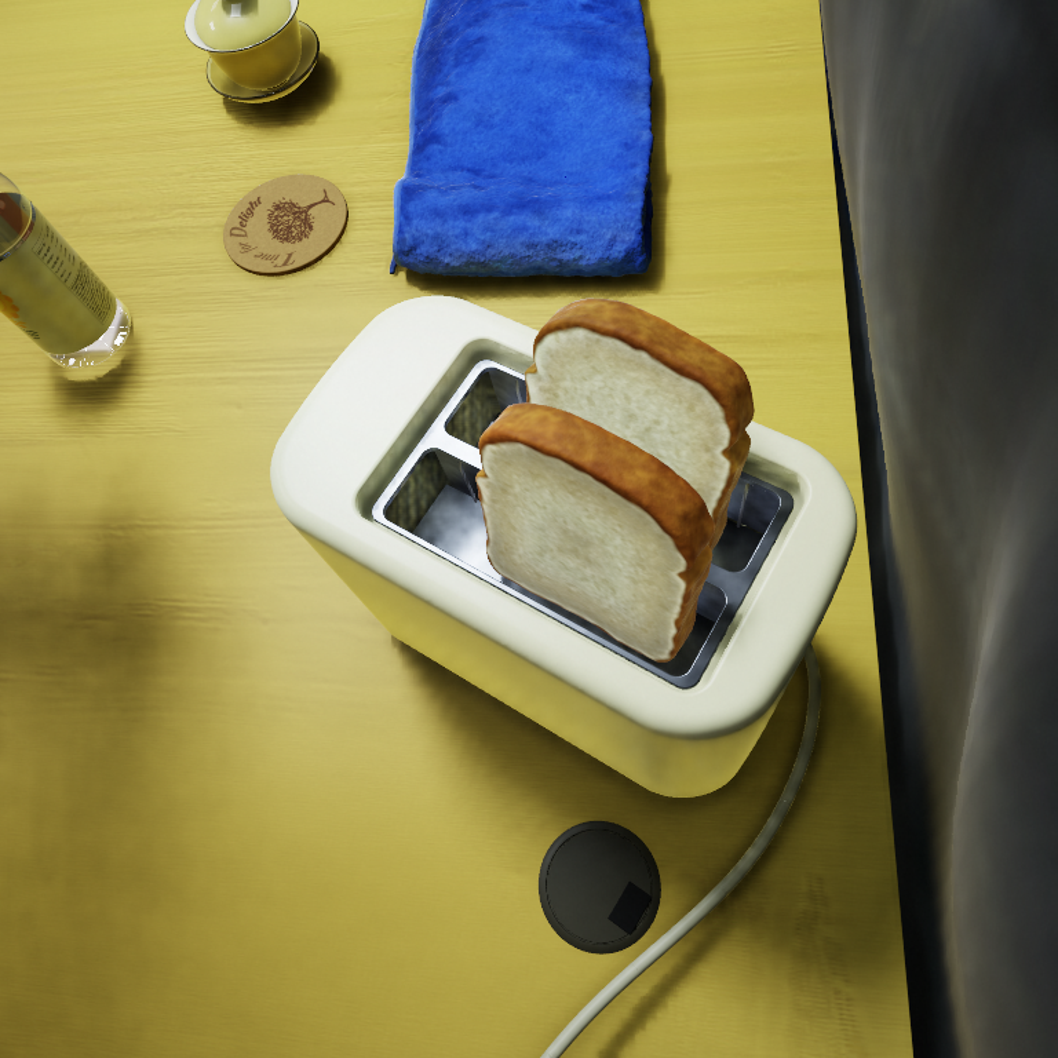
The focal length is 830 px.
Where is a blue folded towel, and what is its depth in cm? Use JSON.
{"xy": [518, 130], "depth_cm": 58.0}
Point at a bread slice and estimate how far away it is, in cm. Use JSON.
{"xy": [612, 504], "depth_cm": 26.2}
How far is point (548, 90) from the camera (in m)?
0.585
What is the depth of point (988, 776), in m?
0.170
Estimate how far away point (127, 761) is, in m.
0.462
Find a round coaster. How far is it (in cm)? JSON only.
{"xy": [296, 232], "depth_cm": 60.4}
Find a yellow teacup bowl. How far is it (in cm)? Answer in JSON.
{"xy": [278, 54], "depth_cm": 63.2}
